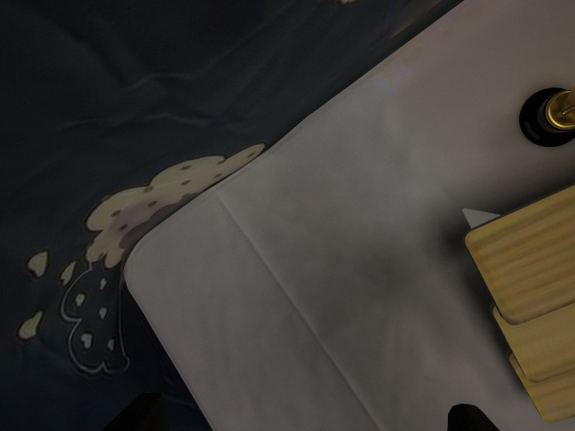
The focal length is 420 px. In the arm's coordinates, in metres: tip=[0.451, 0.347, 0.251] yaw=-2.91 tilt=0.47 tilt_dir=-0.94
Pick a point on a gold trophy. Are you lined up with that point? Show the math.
Gold trophy: pixel (543, 123)
Spot straight below the gripper: (370, 249)
Error right in the picture ≈ 0.128 m
Error up in the picture ≈ 0.107 m
Picture right, in the arm's axes = (cos(yaw), sin(yaw)) = (cos(-2.91), sin(-2.91)) = (-0.973, -0.230)
Picture up, in the arm's axes = (-sin(yaw), cos(yaw)) = (0.230, -0.973)
Move = error right × picture right + error up × picture up = 0.128 × (-0.973, -0.230) + 0.107 × (0.230, -0.973) = (-0.100, -0.134) m
Target = tip + move = (0.451, 0.347) + (-0.100, -0.134) = (0.351, 0.213) m
Length of the move = √((-0.100)² + (-0.134)²) = 0.167 m
Lined up (within 0.02 m)? 0.167 ≥ 0.02, so no
